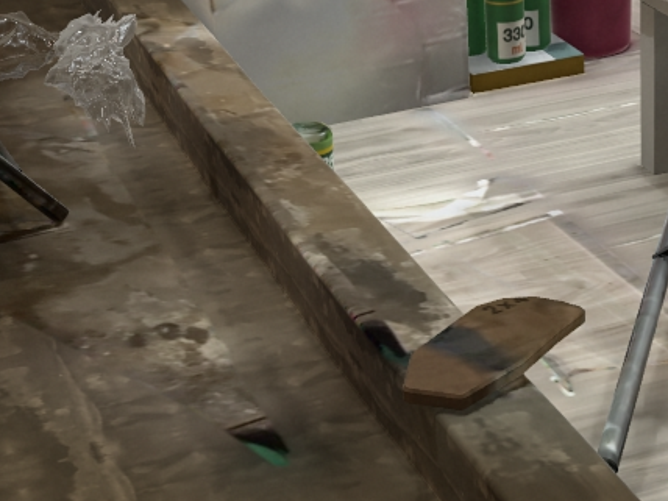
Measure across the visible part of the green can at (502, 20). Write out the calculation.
Real size ≈ 5.6 cm
Edges: (485, 21), (524, 19)
Apparent size = √((524 − 485)² + (21 − 19)²) = 39 px
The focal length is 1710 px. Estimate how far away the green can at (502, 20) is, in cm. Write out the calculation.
Distance from the camera = focal length × real size ÷ apparent size = 1710 × 5.6 ÷ 39 = 245.5 cm
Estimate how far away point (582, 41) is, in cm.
260.4
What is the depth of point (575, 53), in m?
2.542
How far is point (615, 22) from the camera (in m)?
2.598
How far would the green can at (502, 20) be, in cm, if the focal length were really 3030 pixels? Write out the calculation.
Distance from the camera = focal length × real size ÷ apparent size = 3030 × 5.6 ÷ 39 = 435.1 cm
